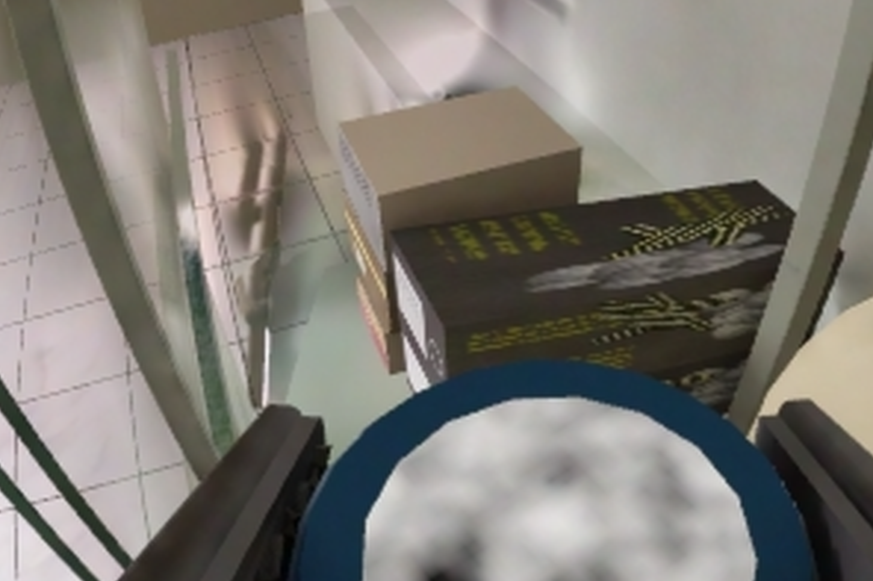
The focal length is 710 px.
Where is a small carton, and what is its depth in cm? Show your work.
Position in the image: (541, 163)
Opposite edges: (351, 202), (560, 124)
Size in the image = √((560 − 351)² + (202 − 124)²) = 223 px
Physical size ≈ 12.0 cm
Distance = focal length × physical size / size in the image = 710 × 12.0 / 223 = 38.2 cm
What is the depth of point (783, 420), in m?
0.06
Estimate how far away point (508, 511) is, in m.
0.05
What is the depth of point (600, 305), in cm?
30.1
